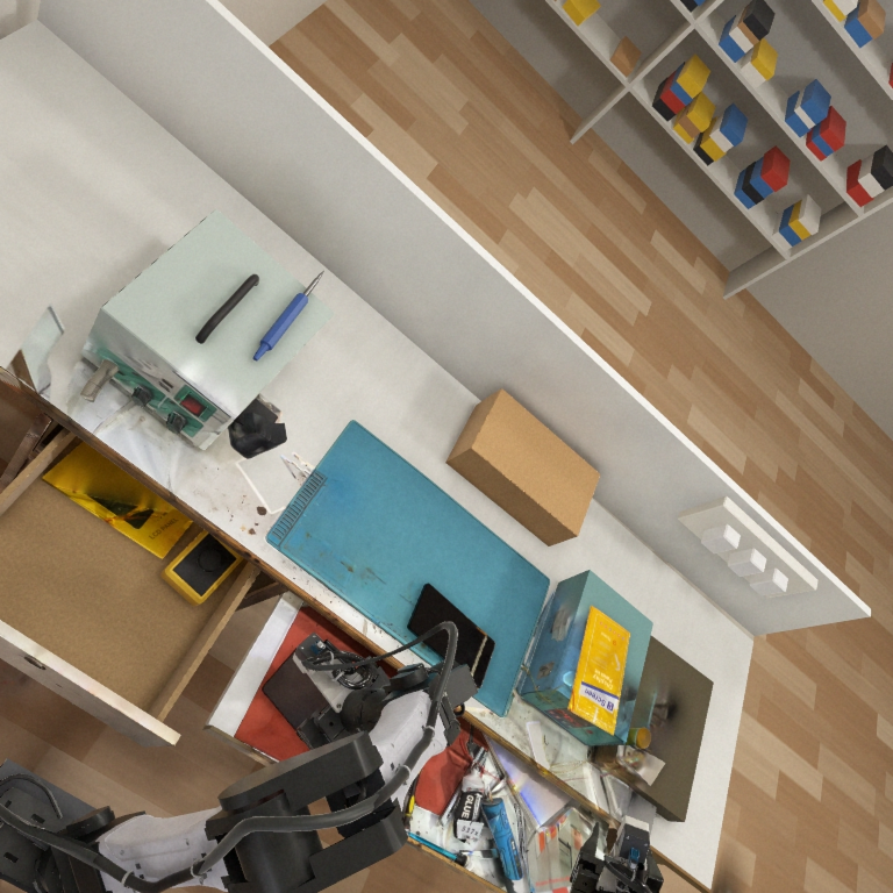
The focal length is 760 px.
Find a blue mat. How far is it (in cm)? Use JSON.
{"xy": [379, 569], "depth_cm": 111.2}
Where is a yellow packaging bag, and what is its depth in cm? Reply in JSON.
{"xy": [604, 705], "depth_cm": 114.1}
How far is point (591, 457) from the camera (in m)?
1.332
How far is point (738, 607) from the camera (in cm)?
148.4
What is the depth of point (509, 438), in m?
1.241
